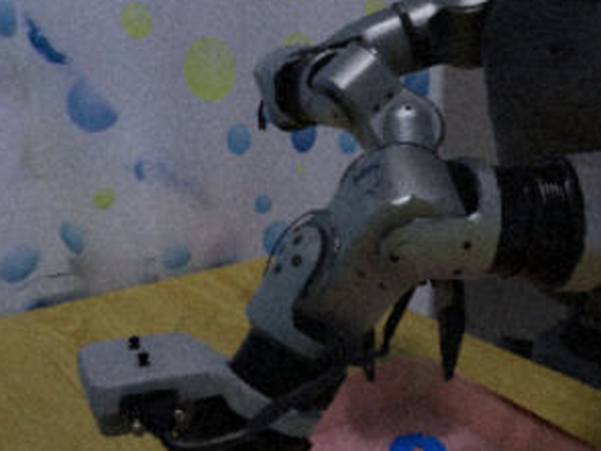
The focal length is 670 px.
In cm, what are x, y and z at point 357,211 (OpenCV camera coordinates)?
(2.6, -0.6, 30.2)

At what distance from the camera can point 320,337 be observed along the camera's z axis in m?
0.369

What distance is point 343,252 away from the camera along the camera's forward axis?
1.005 ft

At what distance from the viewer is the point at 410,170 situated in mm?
302

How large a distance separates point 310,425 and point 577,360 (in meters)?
0.422

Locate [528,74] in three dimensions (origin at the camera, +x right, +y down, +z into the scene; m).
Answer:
(0.187, -0.123, 0.546)

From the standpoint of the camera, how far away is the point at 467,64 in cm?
65.1

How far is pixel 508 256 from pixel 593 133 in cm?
25.3

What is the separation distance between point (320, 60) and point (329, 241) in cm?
26.1

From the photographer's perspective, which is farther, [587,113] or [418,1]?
[418,1]

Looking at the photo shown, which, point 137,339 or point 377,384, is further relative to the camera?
point 377,384

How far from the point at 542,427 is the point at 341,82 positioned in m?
0.283

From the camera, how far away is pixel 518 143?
22.81 inches

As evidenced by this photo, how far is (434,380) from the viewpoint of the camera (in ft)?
1.765

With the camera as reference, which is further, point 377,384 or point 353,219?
point 377,384

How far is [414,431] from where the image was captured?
505mm

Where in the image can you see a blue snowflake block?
(398, 445)

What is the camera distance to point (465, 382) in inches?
20.10
